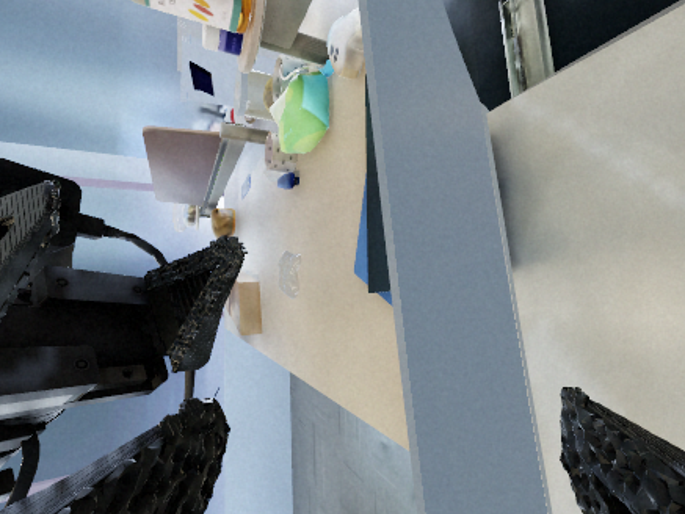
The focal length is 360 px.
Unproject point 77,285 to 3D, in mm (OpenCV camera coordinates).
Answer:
(-136, 15, 204)

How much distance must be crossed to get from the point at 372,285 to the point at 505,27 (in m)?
0.299

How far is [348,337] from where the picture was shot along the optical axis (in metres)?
0.552

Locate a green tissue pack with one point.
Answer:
(297, 127)

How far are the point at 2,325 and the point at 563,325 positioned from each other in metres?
0.281

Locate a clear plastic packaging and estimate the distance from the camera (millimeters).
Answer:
[287,270], 813 millimeters

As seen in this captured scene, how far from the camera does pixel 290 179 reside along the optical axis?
2.562ft

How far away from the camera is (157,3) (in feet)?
1.459

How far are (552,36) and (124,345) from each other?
324 mm

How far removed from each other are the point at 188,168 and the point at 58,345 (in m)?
1.124

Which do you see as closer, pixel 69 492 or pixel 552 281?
pixel 69 492

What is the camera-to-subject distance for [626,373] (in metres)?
0.170

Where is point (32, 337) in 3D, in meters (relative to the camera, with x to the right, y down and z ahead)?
(-0.138, 0.036, 0.179)

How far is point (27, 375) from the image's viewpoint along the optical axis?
0.534ft

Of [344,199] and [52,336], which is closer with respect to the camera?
[52,336]

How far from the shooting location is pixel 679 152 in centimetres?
14.0

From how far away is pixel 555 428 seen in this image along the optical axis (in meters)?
0.214

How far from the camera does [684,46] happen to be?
0.136 m

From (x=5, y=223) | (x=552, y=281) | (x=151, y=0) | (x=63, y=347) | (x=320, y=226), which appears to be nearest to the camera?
(x=5, y=223)
